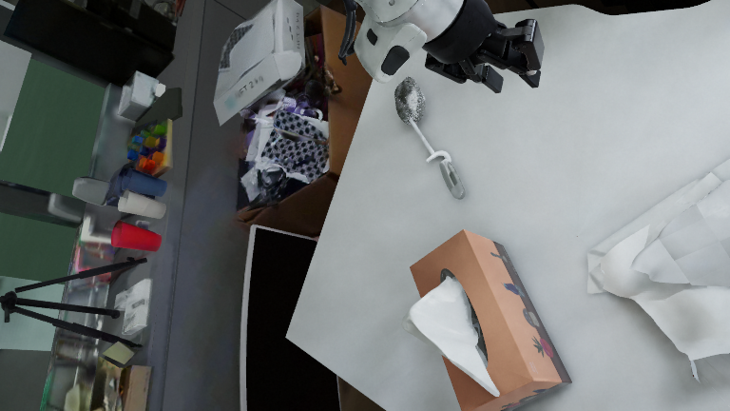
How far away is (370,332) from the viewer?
0.979m

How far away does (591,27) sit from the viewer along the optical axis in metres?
0.816

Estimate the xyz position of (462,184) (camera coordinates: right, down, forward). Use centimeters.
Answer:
(18.2, -4.0, 90.6)

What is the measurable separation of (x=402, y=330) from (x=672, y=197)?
1.644ft

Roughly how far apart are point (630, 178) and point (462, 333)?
33.4 cm

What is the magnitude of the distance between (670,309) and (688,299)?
1.14 inches

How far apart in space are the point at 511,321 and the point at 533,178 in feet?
0.872

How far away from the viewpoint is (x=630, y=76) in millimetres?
747

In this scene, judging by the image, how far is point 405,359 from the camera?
90.1cm

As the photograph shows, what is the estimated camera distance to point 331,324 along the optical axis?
3.490 feet

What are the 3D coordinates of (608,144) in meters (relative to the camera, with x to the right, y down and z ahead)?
(0.372, -0.094, 0.743)

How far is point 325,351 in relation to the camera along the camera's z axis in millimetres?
1054

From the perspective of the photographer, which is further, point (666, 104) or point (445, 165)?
point (445, 165)

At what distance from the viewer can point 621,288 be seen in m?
0.662

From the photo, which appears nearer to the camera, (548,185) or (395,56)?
(395,56)

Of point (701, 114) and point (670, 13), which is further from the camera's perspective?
point (670, 13)

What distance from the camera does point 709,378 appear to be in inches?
22.95
